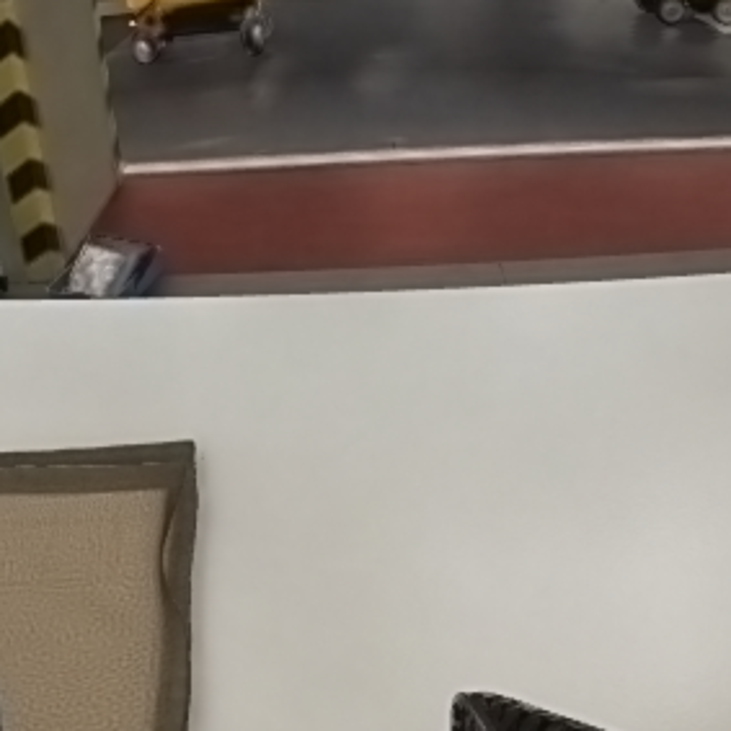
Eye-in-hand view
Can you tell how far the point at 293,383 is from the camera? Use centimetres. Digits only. 43.2
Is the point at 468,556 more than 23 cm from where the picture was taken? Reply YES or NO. YES
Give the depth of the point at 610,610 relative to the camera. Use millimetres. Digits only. 302
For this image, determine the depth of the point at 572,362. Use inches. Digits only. 17.1
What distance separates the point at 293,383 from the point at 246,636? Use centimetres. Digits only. 16.0
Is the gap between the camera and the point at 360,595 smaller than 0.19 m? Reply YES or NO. NO
